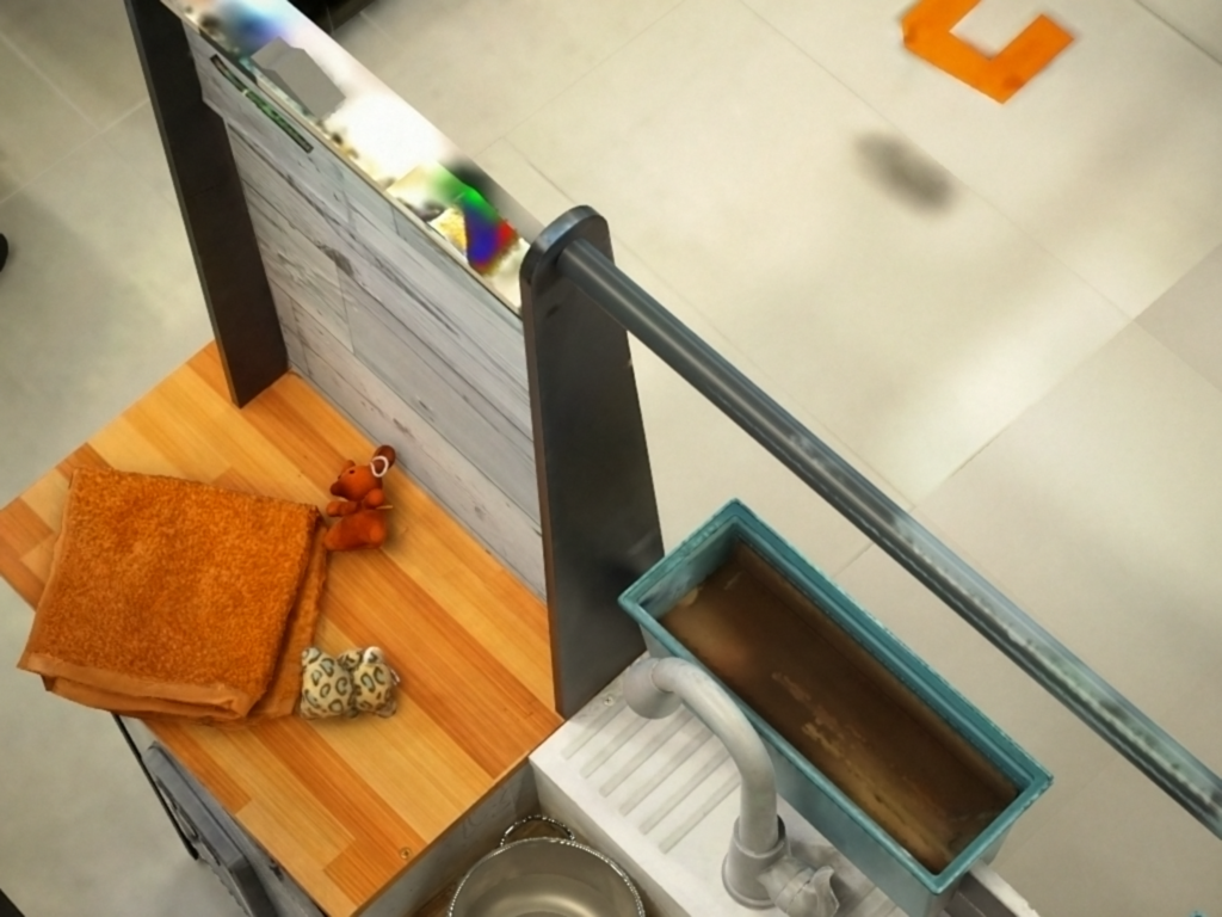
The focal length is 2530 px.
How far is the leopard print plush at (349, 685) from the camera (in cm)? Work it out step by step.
Actual size ≈ 4.6 cm
Edges: (349, 717), (350, 648)
Apparent size = √((350 − 349)² + (717 − 648)²) = 69 px
Depth = focal length × actual size ÷ apparent size = 2530 × 4.6 ÷ 69 = 168.7 cm
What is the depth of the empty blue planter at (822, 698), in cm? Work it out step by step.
Actual size ≈ 26.8 cm
Edges: (668, 554), (993, 858)
Apparent size = √((993 − 668)² + (858 − 554)²) = 445 px
Depth = focal length × actual size ÷ apparent size = 2530 × 26.8 ÷ 445 = 152.4 cm
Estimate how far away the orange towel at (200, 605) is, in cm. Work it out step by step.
Actual size ≈ 19.1 cm
Edges: (48, 575), (316, 629)
Apparent size = √((316 − 48)² + (629 − 575)²) = 273 px
Depth = focal length × actual size ÷ apparent size = 2530 × 19.1 ÷ 273 = 177.0 cm
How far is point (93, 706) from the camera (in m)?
1.674
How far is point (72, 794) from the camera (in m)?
2.291
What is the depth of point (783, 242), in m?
2.544
